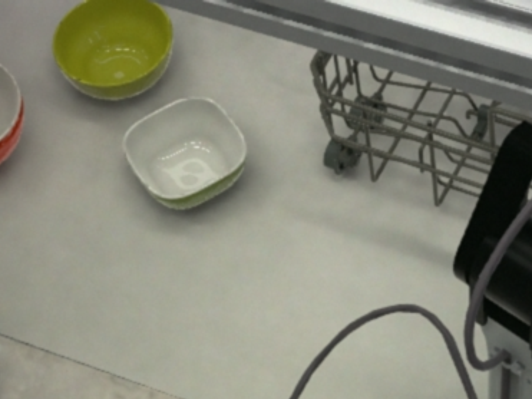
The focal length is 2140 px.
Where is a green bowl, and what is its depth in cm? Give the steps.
Pixel: (108, 65)
Edge pixels: (53, 49), (171, 49)
Span in pixels = 171 - 53 = 118 px
Physical span: about 11.3 cm
Depth = focal length * physical span / span in pixels = 2140 * 11.3 / 118 = 204.9 cm
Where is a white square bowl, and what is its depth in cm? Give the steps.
Pixel: (171, 144)
Edge pixels: (141, 182), (233, 120)
Span in pixels = sqrt((233 - 141)^2 + (182 - 120)^2) = 111 px
Physical span: about 10.3 cm
Depth = focal length * physical span / span in pixels = 2140 * 10.3 / 111 = 198.6 cm
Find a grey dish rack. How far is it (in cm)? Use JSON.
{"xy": [362, 105], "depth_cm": 179.3}
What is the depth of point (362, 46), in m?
0.758
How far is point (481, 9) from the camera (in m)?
0.747
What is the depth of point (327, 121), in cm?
186.4
